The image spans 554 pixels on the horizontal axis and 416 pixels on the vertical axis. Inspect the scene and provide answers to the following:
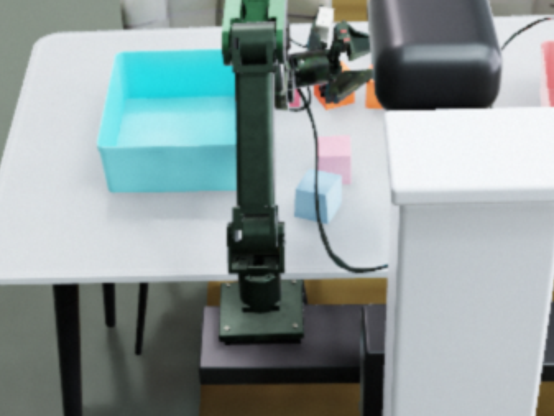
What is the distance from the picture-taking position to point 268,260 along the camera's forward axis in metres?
1.886

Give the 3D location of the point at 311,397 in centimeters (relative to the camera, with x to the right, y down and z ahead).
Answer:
(7.7, 42.0, 295.4)

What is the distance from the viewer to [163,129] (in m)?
2.470

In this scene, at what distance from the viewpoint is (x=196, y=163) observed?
227.1 centimetres

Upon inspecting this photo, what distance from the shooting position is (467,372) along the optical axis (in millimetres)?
1544

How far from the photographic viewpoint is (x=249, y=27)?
1.846 m

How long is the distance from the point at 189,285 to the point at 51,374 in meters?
0.436

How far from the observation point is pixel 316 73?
2160 millimetres

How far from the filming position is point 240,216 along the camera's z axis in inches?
72.75

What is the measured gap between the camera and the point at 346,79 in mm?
2247

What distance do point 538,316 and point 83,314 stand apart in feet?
6.147

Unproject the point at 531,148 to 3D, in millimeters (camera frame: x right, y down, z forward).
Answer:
(267, -61, 1427)

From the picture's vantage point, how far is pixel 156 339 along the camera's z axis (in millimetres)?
3123

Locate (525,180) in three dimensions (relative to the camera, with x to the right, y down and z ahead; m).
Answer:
(0.252, -0.028, 1.382)

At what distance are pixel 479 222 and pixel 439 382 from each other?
234 millimetres
